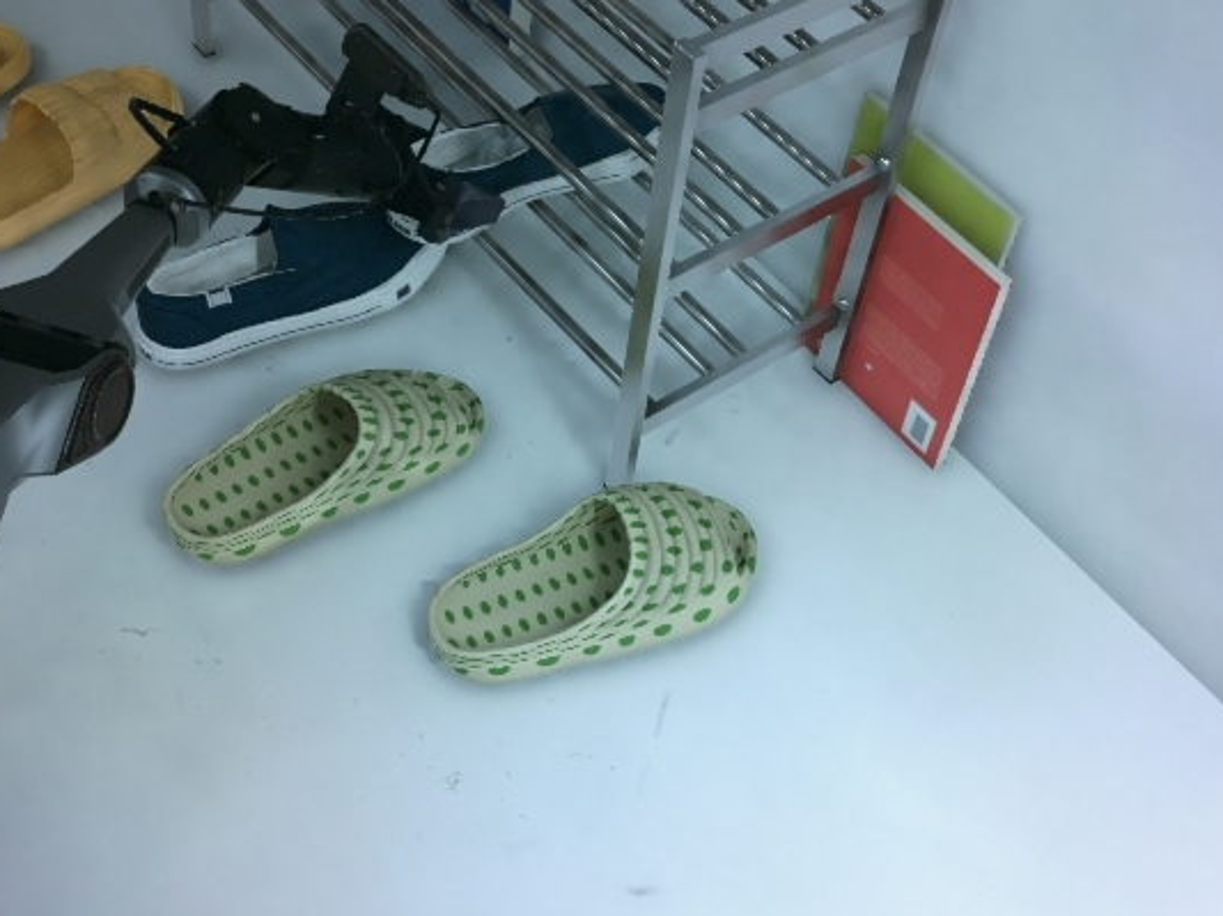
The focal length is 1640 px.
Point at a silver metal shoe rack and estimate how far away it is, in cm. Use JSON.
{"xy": [634, 405], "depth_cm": 115.4}
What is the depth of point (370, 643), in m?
1.143
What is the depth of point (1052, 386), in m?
1.185
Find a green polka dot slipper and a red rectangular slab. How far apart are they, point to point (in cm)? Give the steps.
Green polka dot slipper: at (230, 513), depth ≈ 118.1 cm
Red rectangular slab: at (944, 340), depth ≈ 121.0 cm
Gap in the image plane ≈ 53.5 cm
Depth gap = 121.0 − 118.1 = 2.9 cm
Distance = √(gap in the image plane² + depth gap²) = √(53.5² + 2.9²) = 53.6 cm
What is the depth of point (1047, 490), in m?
1.238
